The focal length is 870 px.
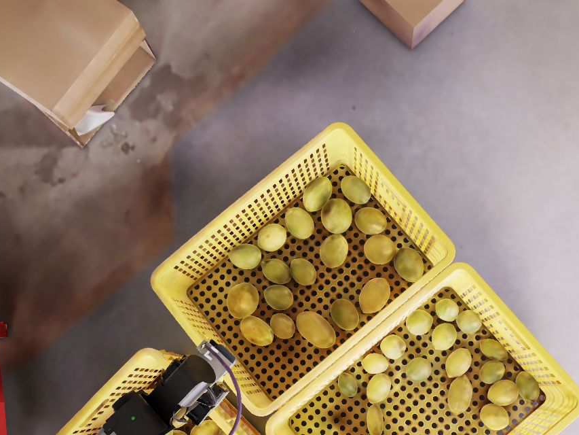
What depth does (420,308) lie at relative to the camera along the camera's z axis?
185.2cm

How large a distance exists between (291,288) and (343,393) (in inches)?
9.75

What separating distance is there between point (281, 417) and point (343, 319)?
300 millimetres

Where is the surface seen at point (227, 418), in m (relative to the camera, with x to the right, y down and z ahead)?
(-0.121, 0.390, 1.695)

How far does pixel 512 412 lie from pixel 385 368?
0.277 metres

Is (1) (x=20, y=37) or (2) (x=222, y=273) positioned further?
(2) (x=222, y=273)

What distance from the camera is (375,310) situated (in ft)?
5.984

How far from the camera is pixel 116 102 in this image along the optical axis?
2.002 meters

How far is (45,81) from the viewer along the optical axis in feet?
5.746

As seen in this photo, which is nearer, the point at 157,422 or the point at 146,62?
the point at 157,422

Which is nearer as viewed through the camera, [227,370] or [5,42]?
[227,370]

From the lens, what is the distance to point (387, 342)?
1803 millimetres

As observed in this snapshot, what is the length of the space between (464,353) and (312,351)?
0.317 meters

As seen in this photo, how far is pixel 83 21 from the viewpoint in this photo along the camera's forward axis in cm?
176.9

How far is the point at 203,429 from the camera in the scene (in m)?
1.798

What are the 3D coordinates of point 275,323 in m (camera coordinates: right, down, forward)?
(-0.030, 0.223, 1.830)

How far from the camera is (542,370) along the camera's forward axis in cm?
166.1

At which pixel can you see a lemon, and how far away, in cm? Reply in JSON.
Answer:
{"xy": [263, 336], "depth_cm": 182.1}
